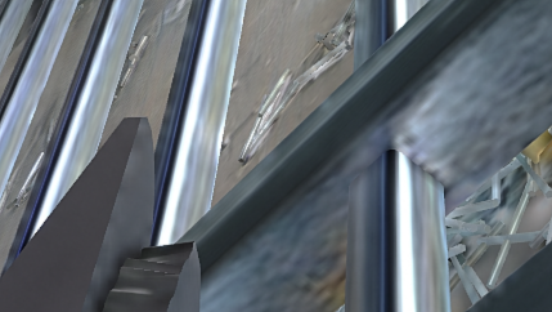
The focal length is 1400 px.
does the spot at (321, 276) exceed 0.92 m in distance from the camera Answer: no
what is distance of the spot at (290, 245) to the camera
Use a full sentence. Answer: The z-distance from the camera to the spot at (290, 245) is 0.408 m.
Depth reading at the spot at (27, 253)? Use a full sentence. Answer: The distance from the camera to the spot at (27, 253) comes out to 0.069 m.
Is the separation between the spot at (357, 139) and the camera under 0.21 m? Answer: no
Q: distance between the spot at (290, 245) and the spot at (440, 196)? Use a full sentence. Answer: Measured point to point, the spot at (290, 245) and the spot at (440, 196) are 0.049 m apart.
What's the depth to the spot at (332, 227)? Use a full sentence. Answer: The scene depth at the spot at (332, 227) is 0.403 m.
Depth to the spot at (440, 196), please. Use a full sentence. Answer: In camera coordinates, the spot at (440, 196) has a depth of 0.386 m.
Kindly provide the distance between the spot at (357, 139) and the spot at (332, 227). Use a full sentence. Answer: The straight-line distance between the spot at (357, 139) and the spot at (332, 227) is 0.031 m.
